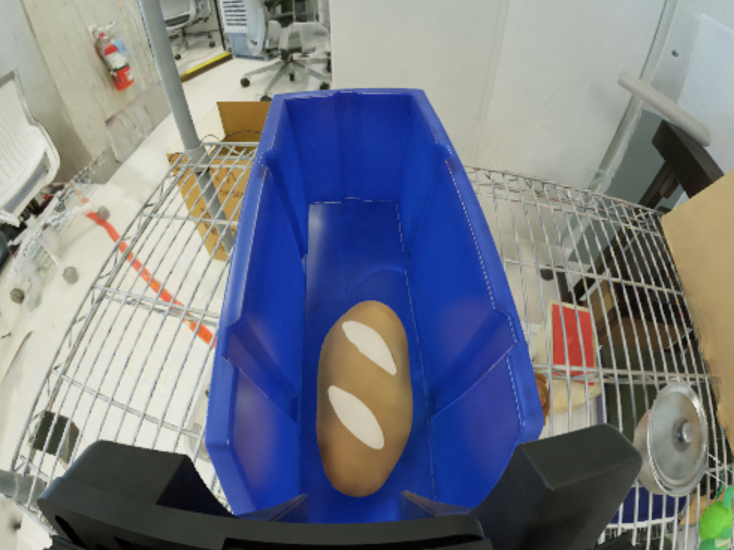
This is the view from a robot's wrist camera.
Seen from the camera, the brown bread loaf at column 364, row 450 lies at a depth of 19.3 centimetres.
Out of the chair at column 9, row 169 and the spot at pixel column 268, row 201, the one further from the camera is the chair at column 9, row 169.
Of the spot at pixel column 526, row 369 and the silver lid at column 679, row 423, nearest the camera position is the spot at pixel column 526, row 369.
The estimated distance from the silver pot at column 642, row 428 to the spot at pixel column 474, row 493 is 20.2 centimetres.
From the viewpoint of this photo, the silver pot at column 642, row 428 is 22.3 centimetres away.
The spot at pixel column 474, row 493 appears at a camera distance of 15.3 centimetres.
